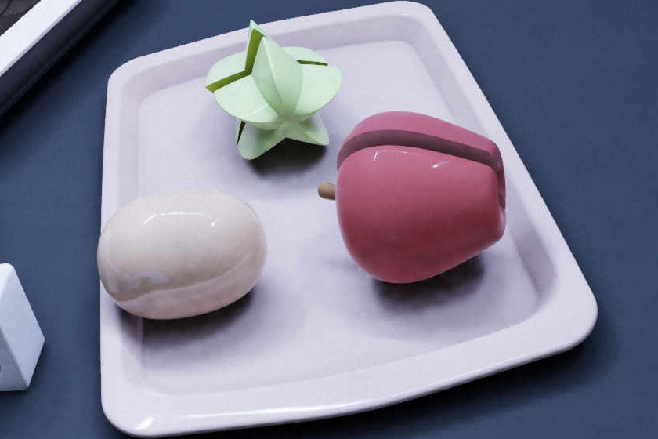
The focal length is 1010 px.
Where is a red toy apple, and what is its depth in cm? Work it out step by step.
Location: (446, 197)
Edge pixels: (339, 229), (498, 147)
Apparent size = sqrt((498 - 339)^2 + (229 - 147)^2) = 179 px
Real size: about 5.4 cm
Depth = focal length * real size / apparent size = 1010 * 5.4 / 179 = 30.5 cm
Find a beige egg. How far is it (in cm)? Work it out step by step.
Location: (227, 254)
Edge pixels: (98, 267), (267, 239)
Apparent size = sqrt((267 - 98)^2 + (267 - 239)^2) = 171 px
Real size: about 5.4 cm
Depth = focal length * real size / apparent size = 1010 * 5.4 / 171 = 31.9 cm
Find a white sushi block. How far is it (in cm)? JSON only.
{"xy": [3, 351], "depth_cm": 31.2}
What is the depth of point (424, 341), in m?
0.304
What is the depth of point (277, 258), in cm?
34.7
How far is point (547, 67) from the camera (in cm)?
41.5
